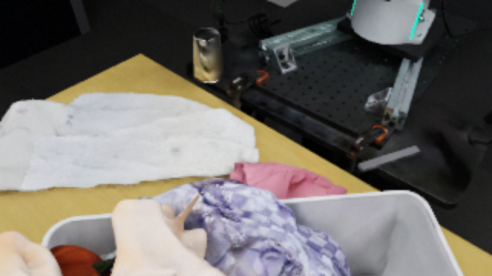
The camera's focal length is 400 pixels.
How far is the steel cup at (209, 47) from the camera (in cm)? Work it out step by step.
Actual size ≈ 10.4 cm
Edge pixels: (209, 27), (209, 82)
Size in the image = 82 - 27 = 55 px
Distance = focal length × actual size / size in the image = 400 × 10.4 / 55 = 75.6 cm
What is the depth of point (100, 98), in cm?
73.7
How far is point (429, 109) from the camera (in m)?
0.817
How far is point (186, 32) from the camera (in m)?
2.345
